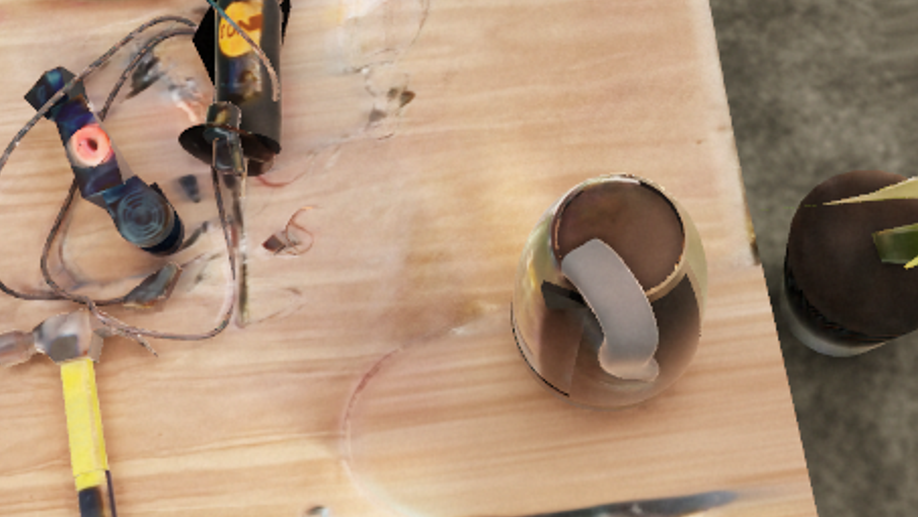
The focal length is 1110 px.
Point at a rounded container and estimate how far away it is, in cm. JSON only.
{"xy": [596, 280], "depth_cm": 70.3}
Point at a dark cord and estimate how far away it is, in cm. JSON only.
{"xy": [148, 299], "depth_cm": 94.3}
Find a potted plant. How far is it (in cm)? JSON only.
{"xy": [870, 254], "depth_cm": 139.3}
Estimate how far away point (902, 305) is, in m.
1.36
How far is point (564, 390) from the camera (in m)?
0.87
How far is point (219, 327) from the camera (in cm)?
94.0
